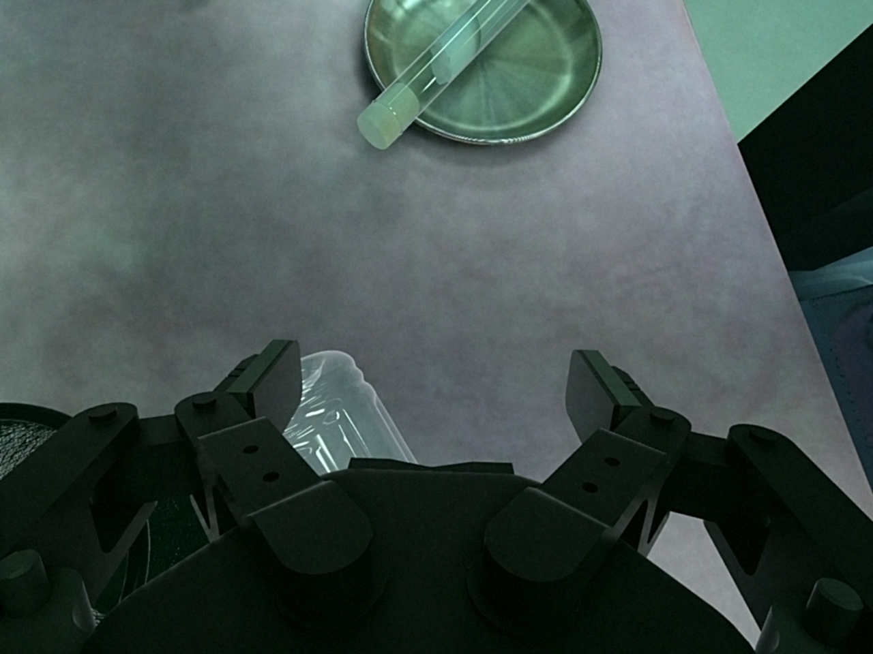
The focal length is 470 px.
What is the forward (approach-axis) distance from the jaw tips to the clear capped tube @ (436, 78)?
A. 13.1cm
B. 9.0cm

A

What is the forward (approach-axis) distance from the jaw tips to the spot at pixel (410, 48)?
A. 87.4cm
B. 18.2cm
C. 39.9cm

B

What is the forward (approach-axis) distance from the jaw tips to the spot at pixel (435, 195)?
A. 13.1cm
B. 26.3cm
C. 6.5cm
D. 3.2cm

A

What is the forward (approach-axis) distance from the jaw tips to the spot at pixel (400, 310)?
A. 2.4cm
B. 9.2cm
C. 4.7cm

B

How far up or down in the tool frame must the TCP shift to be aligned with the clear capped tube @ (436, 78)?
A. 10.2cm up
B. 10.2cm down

A

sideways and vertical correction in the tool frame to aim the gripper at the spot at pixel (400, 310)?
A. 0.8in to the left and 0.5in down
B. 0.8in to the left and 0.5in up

A

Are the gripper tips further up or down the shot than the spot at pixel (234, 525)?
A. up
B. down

A

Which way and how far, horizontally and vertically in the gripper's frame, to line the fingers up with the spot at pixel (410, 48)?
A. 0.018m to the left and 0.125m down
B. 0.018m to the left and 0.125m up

B

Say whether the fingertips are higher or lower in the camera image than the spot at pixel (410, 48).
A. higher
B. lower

B

